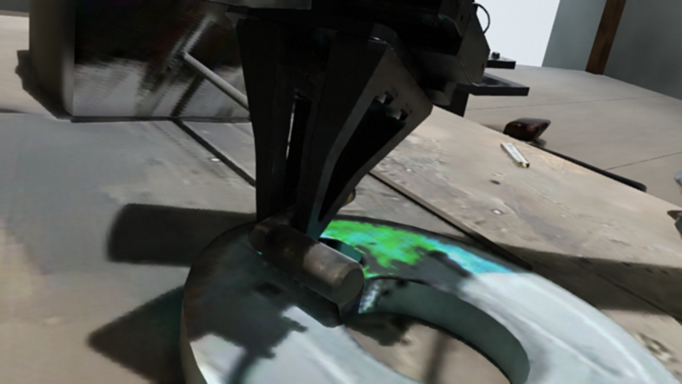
the long thin strip at (427, 205) depth (from camera) - 382 millimeters
the small metal strip at (513, 155) depth estimate - 518 millimeters
the small metal strip at (513, 155)–the long thin strip at (427, 205) distance - 166 millimeters
